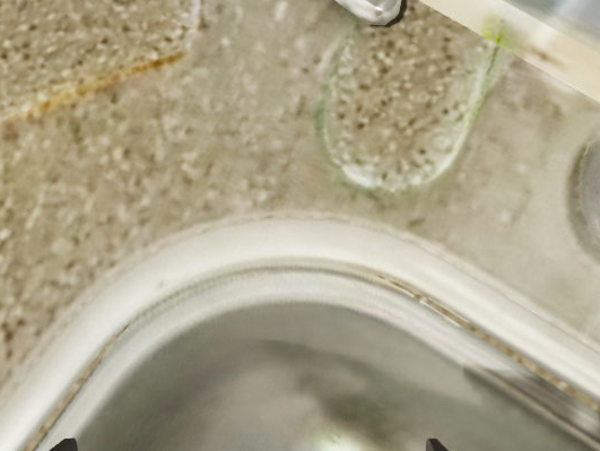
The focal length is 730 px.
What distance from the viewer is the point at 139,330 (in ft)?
0.76

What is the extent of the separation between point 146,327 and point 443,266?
9.7cm

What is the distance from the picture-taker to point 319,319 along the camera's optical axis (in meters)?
0.25

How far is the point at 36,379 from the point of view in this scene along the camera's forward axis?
22.2 cm

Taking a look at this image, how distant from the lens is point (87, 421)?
0.733 ft

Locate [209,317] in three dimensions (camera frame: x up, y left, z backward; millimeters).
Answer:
(-30, 29, -234)

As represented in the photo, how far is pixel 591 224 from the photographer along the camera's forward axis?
235 millimetres

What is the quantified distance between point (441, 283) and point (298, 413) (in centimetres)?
15.7

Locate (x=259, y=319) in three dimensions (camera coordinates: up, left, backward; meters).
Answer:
(-0.032, 0.014, -0.244)

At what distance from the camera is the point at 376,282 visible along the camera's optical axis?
0.770ft

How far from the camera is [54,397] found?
22.0 cm

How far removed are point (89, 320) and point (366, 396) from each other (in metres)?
0.16

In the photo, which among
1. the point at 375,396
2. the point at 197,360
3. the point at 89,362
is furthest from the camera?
the point at 375,396

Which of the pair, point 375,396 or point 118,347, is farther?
point 375,396

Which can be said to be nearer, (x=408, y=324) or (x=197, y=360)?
(x=408, y=324)

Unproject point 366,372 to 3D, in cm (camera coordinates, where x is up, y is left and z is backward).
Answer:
(-6.3, -2.8, -30.9)

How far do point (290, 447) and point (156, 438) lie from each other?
9.6cm

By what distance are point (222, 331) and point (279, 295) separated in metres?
0.03

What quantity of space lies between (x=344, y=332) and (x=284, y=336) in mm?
25

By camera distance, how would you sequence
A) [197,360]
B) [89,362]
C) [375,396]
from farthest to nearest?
[375,396] > [197,360] > [89,362]

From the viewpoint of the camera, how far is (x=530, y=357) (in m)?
0.22

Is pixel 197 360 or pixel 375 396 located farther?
pixel 375 396

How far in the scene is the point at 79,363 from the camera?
22.3 cm
